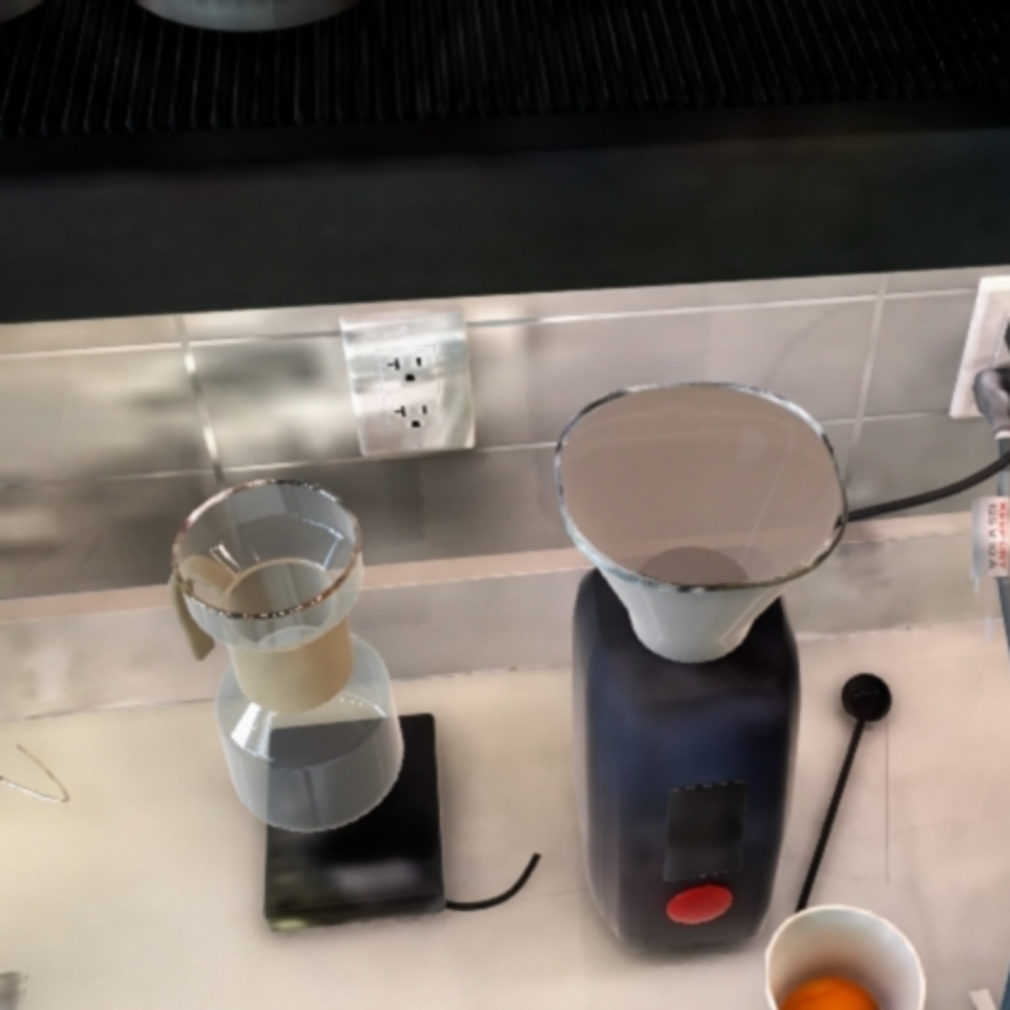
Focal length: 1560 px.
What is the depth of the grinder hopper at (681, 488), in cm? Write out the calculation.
True span ≈ 14.5 cm
Opposite edges: (558, 488), (845, 488)
Apparent span = 845 - 558 = 287 px
Distance = focal length · true span / apparent span = 1560 · 14.5 / 287 = 78.8 cm
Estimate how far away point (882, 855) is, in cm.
102.8
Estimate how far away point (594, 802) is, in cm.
89.5
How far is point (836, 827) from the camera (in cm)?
104.0
